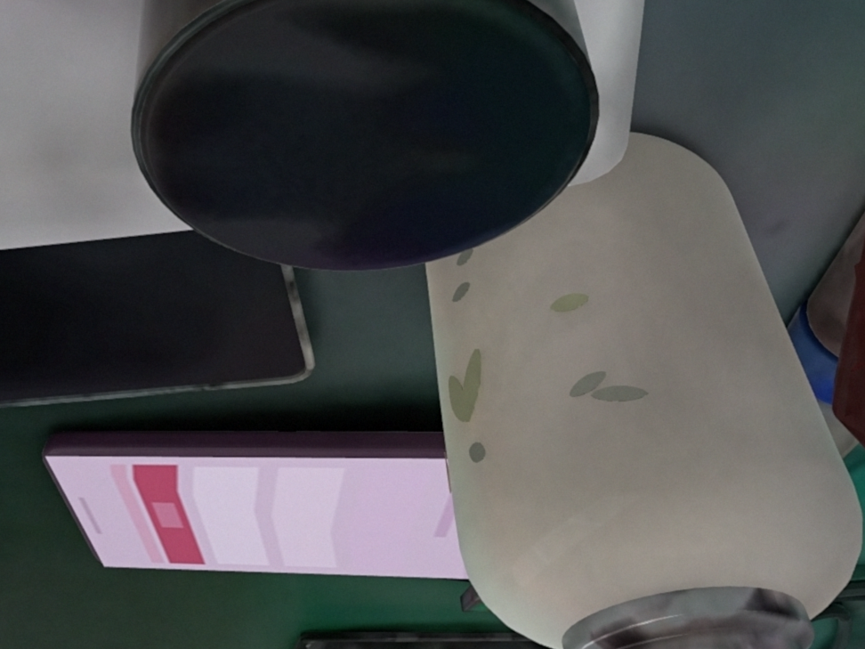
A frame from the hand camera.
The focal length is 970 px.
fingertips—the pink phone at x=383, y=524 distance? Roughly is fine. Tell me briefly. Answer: Roughly 9 inches.
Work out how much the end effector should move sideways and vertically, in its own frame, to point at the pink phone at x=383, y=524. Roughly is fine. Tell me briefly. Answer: It's 1 inch to the right and 6 inches down.
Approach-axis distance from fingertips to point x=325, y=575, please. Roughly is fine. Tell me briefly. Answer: I'd say 10 inches.
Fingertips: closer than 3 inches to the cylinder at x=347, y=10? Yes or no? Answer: yes
